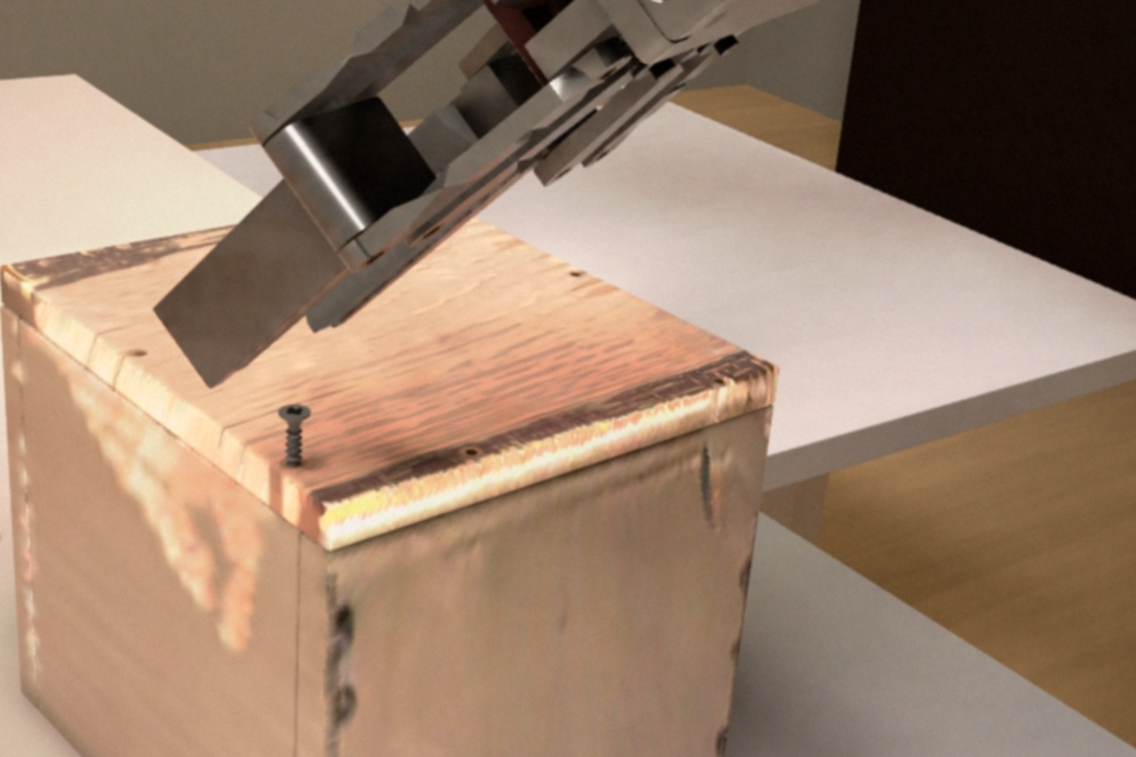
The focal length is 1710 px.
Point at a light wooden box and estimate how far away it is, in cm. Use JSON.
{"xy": [577, 679], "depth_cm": 46.4}
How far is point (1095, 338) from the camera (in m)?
1.20
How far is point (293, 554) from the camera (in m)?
0.40
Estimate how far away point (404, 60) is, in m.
0.31
